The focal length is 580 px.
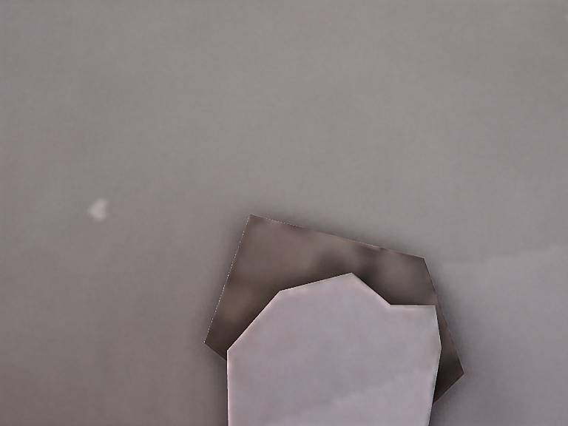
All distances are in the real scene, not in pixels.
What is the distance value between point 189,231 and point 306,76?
0.04m

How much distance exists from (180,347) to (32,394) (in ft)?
0.09

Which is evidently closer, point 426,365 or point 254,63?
point 426,365

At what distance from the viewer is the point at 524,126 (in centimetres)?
11.4

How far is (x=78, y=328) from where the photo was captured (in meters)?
0.11

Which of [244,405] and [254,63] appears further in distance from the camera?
[254,63]

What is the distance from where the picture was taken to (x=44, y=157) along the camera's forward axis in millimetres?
119

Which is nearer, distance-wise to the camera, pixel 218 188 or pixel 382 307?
pixel 382 307

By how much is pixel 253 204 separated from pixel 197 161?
1.5 cm

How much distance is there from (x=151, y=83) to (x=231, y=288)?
0.05 metres

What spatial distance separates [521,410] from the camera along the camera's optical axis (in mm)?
102

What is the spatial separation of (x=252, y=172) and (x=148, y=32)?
0.130 ft

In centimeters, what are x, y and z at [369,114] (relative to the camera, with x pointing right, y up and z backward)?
(1.7, 2.0, -11.7)

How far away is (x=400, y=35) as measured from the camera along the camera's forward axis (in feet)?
0.40

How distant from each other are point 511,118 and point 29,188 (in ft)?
0.32

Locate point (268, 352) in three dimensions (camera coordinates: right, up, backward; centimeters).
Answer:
(-0.3, -2.3, -9.4)

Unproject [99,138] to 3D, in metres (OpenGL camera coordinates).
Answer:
(-0.038, 0.015, -0.119)

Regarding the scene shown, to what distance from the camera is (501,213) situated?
0.362 ft

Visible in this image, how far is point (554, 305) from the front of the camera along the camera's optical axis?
106mm

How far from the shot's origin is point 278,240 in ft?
0.34

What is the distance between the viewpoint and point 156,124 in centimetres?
11.9
